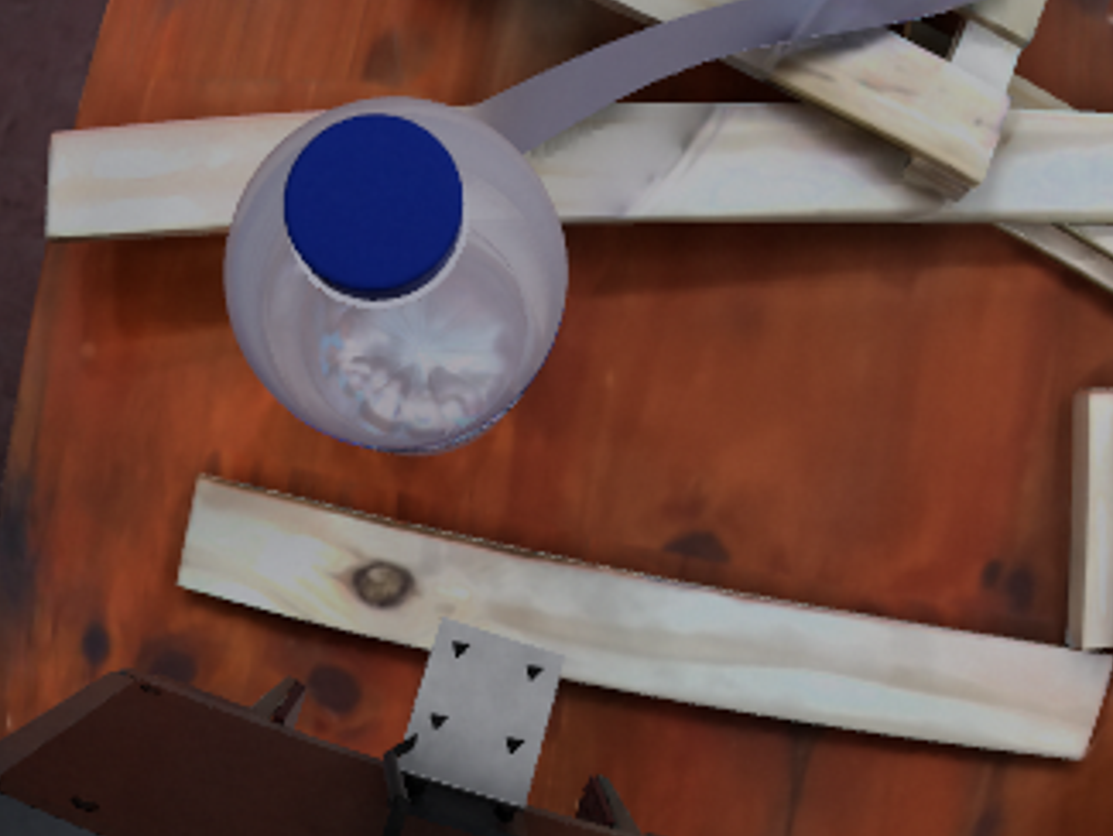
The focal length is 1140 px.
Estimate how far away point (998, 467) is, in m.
0.486
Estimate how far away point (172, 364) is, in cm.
42.0
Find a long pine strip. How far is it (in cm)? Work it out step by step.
Pixel: (868, 666)
Edges: (631, 691), (654, 576)
Apparent size = √((654 − 631)² + (691 − 576)²) = 117 px
True size ≈ 4.7 cm
Depth = focal length × true size / apparent size = 1140 × 4.7 / 117 = 45.8 cm
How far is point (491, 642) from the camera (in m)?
0.228
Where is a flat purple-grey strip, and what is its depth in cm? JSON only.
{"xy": [878, 1], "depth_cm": 43.4}
